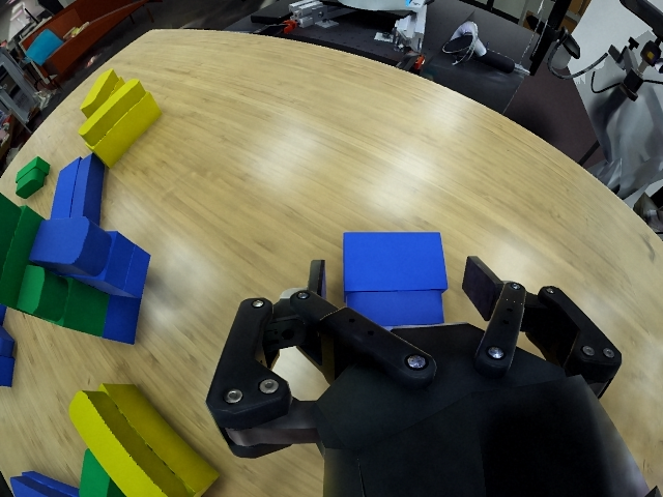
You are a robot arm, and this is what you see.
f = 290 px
Input: Which one is more distant from the lens: the yellow block seen at (120,420) or the hand controller seen at (498,62)?
Output: The hand controller.
Input: How far is the green block seen at (53,295) from me, looking through this camera in cm?
Output: 10.8 cm.
Input: What's the camera depth reading for pixel (96,442) in cm?
Output: 10.0 cm.
Input: what's the gap in depth from pixel (480,265) to pixel (68,154)
Use cm.
Output: 14.1 cm.
Input: Are the camera and pixel (398,382) more than 10 cm apart? Write 1 for yes and 0 for no.
Output: 0
Input: What's the camera depth reading for pixel (151,205) in cm?
Output: 23.2 cm.
Input: Straight-line distance, pixel (398,382) to the yellow block seen at (120,420) in cm?
Output: 17.1 cm.
Input: Okay, pixel (116,223) versus pixel (367,272): which one's closer to the camera?
Output: Pixel (367,272).
